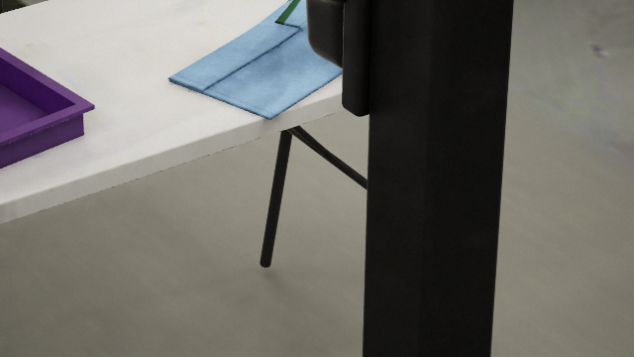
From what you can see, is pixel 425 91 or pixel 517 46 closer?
pixel 425 91

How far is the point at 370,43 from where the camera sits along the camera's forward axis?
323.7 centimetres

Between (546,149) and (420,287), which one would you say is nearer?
(420,287)

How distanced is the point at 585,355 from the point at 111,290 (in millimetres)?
1008

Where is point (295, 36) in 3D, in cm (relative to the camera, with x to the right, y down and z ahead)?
(-3.9, -26.0, 396.3)

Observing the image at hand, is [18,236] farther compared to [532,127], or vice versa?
[532,127]

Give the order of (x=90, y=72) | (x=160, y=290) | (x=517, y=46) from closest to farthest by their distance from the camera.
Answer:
(x=90, y=72) < (x=160, y=290) < (x=517, y=46)

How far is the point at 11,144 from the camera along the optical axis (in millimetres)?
3544

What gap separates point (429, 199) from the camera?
127.40 inches

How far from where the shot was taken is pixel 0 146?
3510 mm

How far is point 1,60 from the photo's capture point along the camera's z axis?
375.7cm

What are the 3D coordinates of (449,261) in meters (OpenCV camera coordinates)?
(0.202, 0.127, 3.312)

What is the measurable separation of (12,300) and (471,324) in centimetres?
144.5

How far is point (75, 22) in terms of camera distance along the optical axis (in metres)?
4.005

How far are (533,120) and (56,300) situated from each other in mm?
1345

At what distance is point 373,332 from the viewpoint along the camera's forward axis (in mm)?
3472

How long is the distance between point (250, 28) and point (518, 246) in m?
1.055

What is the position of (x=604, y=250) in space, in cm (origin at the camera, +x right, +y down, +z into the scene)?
(63.4, 15.8, 477.2)

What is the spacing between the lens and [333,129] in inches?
204.81

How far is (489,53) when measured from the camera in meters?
3.170

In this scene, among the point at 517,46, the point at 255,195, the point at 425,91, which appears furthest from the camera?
the point at 517,46

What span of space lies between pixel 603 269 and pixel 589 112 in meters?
0.696

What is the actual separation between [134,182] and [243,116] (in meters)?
1.294
